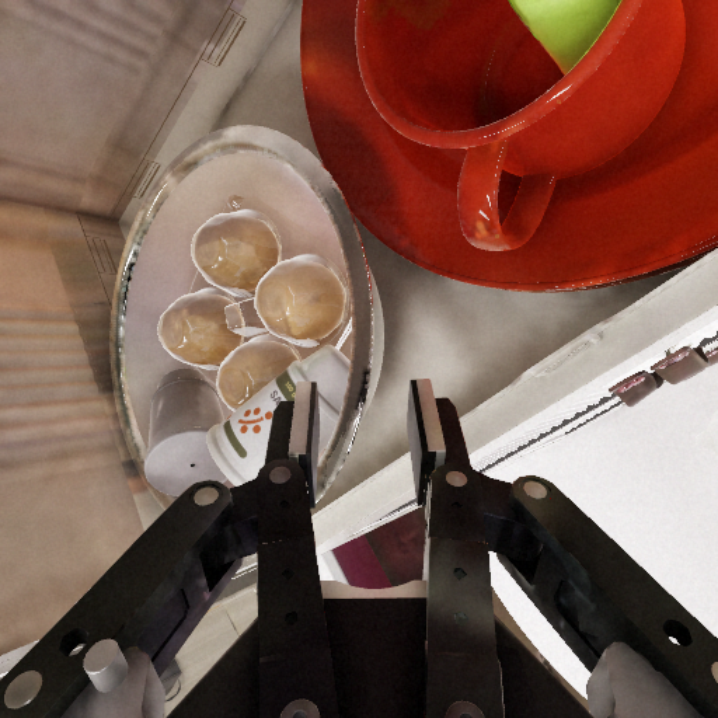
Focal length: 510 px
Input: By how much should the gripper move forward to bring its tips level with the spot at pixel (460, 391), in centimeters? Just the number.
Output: 6.3
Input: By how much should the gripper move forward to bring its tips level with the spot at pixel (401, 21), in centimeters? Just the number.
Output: 7.7
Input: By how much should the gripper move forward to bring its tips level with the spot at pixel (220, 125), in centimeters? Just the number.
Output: 25.5
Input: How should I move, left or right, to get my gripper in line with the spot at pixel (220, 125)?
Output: left
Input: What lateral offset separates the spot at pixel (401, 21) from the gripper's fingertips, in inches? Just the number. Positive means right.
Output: 0.5
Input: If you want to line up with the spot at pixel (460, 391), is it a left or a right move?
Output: right
